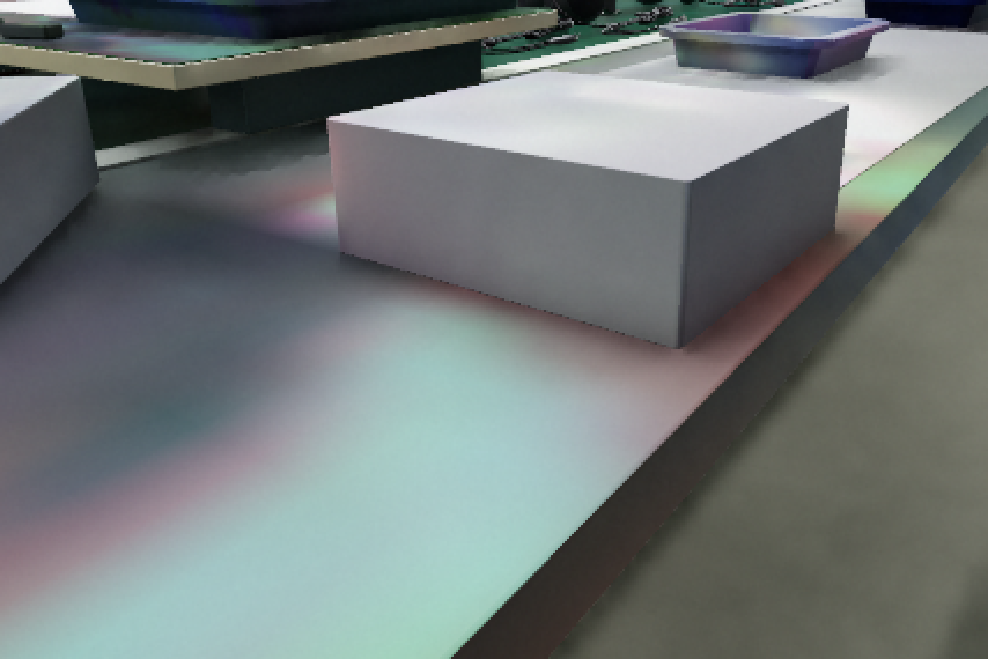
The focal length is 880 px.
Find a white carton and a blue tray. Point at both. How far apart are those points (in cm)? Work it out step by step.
White carton: pixel (454, 179), depth ≈ 33.5 cm
Blue tray: pixel (195, 15), depth ≈ 62.0 cm
Gap across the image ≈ 25.9 cm
Depth gap = 62.0 − 33.5 = 28.5 cm
Total distance = √(gap across the image² + depth gap²) = √(25.9² + 28.5²) = 38.5 cm
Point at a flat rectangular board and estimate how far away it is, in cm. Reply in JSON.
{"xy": [139, 56], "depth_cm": 52.6}
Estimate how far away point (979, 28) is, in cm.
122.0
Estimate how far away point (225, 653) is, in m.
0.176
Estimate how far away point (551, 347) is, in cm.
30.3
